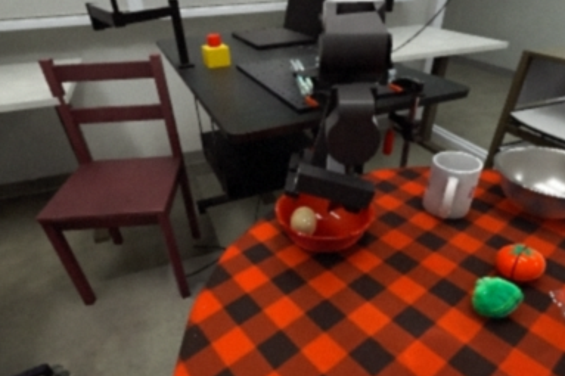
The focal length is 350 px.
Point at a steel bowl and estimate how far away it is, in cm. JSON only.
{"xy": [536, 170], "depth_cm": 71.0}
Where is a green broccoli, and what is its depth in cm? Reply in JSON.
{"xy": [483, 292], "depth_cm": 45.3}
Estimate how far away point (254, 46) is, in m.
1.303
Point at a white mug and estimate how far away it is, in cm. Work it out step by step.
Location: (450, 195)
Opposite edges: (427, 177), (474, 191)
Span in pixels = √((474 - 427)² + (191 - 177)²) = 49 px
True span ≈ 8.2 cm
Depth = focal length · true span / span in pixels = 350 · 8.2 / 49 = 58.6 cm
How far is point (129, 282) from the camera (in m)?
1.561
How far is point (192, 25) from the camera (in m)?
2.011
